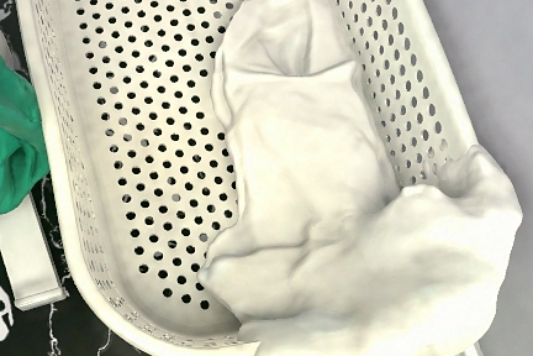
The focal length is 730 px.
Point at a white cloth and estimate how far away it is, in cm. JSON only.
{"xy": [364, 293], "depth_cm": 39.9}
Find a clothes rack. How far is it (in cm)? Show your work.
Position in the image: (32, 283)
Endpoints: (10, 211), (42, 305)
Span in the image = sqrt((42 - 10)**2 + (305 - 211)**2) = 99 px
Actual span ~ 6.3 cm
Depth = focal length * actual span / span in the image = 730 * 6.3 / 99 = 46.5 cm
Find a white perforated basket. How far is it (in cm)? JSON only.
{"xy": [85, 186], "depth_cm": 45.7}
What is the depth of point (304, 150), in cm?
47.4
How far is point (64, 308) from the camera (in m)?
0.471
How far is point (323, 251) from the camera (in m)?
0.441
